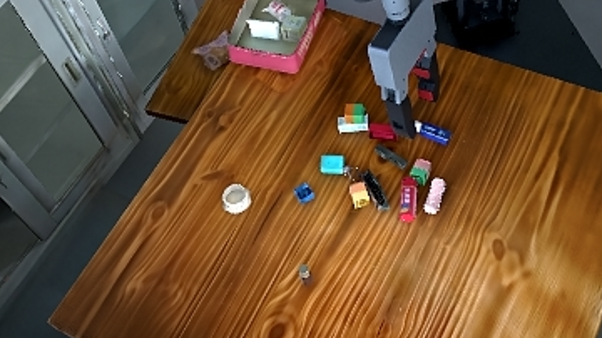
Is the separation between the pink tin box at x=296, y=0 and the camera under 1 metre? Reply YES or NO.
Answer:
NO
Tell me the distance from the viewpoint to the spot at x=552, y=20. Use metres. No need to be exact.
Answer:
about 2.2 metres
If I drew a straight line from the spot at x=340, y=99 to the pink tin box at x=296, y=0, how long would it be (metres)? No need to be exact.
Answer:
about 0.3 metres
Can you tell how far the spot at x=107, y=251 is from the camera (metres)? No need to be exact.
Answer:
about 1.6 metres
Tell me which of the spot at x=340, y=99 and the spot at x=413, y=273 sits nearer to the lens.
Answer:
the spot at x=413, y=273
